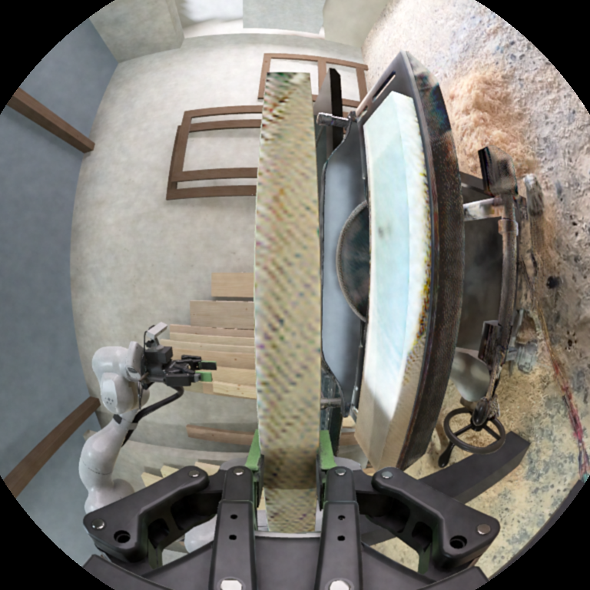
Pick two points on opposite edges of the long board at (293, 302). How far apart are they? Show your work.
True size ≈ 2.8 cm
Endpoints: (254, 302), (320, 302)
Size in the image = 320 − 254 = 66 px
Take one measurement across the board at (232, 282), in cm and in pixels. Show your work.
True size ≈ 19.3 cm
Endpoints: (232, 272), (232, 296)
Size in the image = 296 − 272 = 24 px
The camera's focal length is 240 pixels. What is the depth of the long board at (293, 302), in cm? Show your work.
Depth = focal length × true size / size in the image = 240 × 2.8 / 66 = 10.2 cm
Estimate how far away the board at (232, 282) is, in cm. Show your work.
Depth = focal length × true size / size in the image = 240 × 19.3 / 24 = 193.0 cm
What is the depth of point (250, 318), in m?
1.926
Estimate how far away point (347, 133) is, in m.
0.351
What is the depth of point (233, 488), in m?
0.067
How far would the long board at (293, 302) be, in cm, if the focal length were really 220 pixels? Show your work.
Depth = focal length × true size / size in the image = 220 × 2.8 / 66 = 9.3 cm
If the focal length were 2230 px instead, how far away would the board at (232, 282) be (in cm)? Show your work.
Depth = focal length × true size / size in the image = 2230 × 19.3 / 24 = 1793.3 cm
